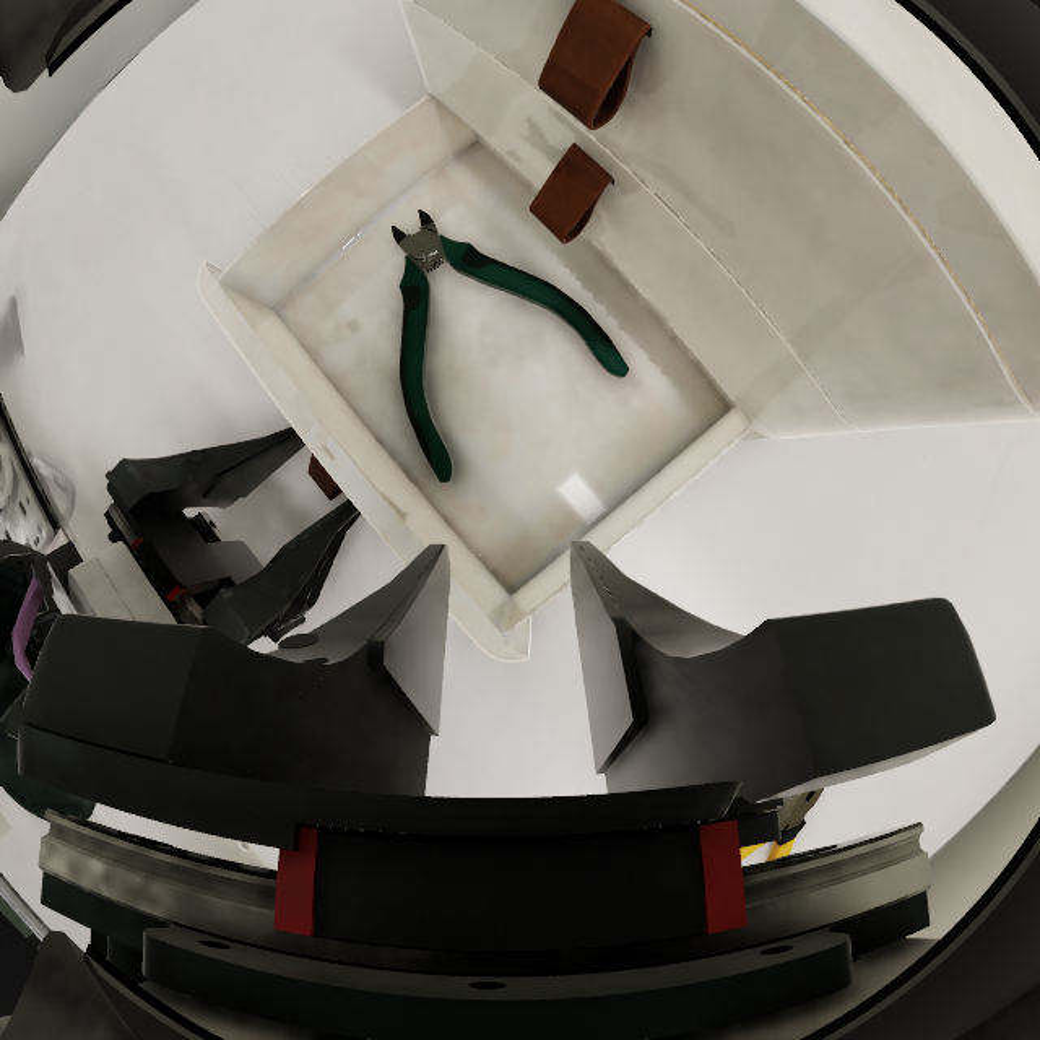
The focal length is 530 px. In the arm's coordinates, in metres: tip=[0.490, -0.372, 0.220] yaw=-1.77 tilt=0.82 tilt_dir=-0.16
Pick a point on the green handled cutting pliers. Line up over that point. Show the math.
Green handled cutting pliers: at (413, 283)
Going straight down, the gripper lands at: (525, 498)
Error right in the image ≈ -0.061 m
Error up in the image ≈ 0.126 m
Image right, in the arm's axes = (cos(yaw), sin(yaw)) = (cos(-1.77), sin(-1.77)) = (-0.198, -0.980)
Image up, in the arm's axes = (-sin(yaw), cos(yaw)) = (0.980, -0.198)
Move = error right * image right + error up * image up = -0.061 * (-0.198, -0.980) + 0.126 * (0.980, -0.198) = (0.136, 0.035) m
Goal = tip + move = (0.490, -0.372) + (0.136, 0.035) = (0.626, -0.337) m
Distance to move = sqrt(0.136^2 + 0.035^2) = 0.140 m
Already lined up (within 0.02 m)? 0.140 >= 0.02, so no
